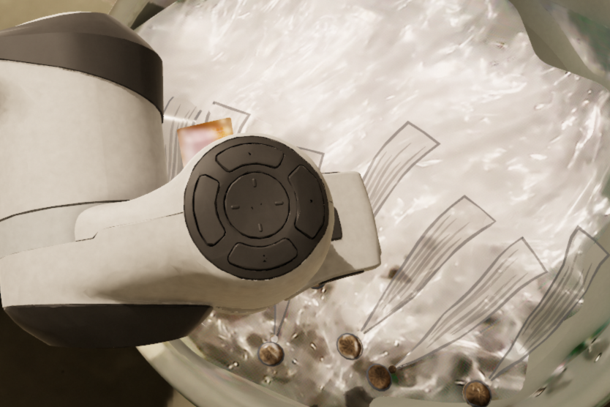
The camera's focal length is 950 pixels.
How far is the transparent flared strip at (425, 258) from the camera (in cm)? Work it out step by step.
True span ≈ 18.4 cm
Edge pixels: (337, 347), (479, 206)
Span in the image = √((479 - 337)² + (347 - 206)²) = 200 px
Distance from the camera = focal length · true span / span in the image = 950 · 18.4 / 200 = 87.4 cm
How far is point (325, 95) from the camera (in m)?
0.93
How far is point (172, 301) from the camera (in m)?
0.47
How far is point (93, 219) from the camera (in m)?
0.47
